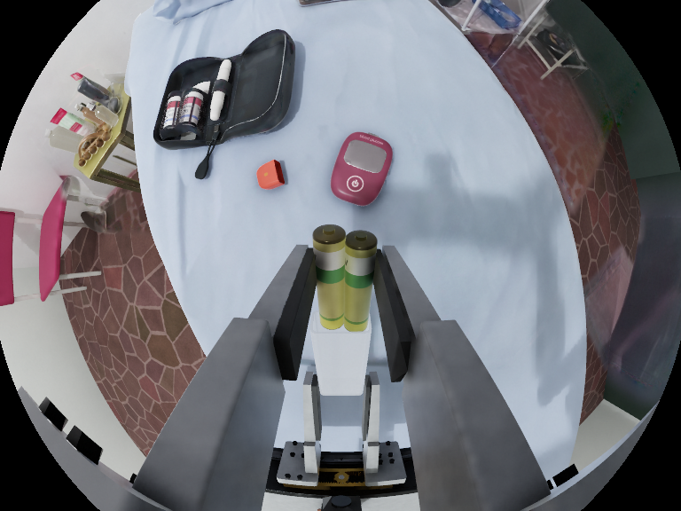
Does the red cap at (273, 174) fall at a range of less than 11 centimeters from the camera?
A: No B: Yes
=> A
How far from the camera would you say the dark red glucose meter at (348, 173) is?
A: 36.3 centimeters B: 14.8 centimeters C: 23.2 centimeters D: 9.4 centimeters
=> C
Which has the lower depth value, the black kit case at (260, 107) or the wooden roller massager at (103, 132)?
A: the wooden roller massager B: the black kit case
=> B
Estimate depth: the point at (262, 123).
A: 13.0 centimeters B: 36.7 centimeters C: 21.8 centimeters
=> C
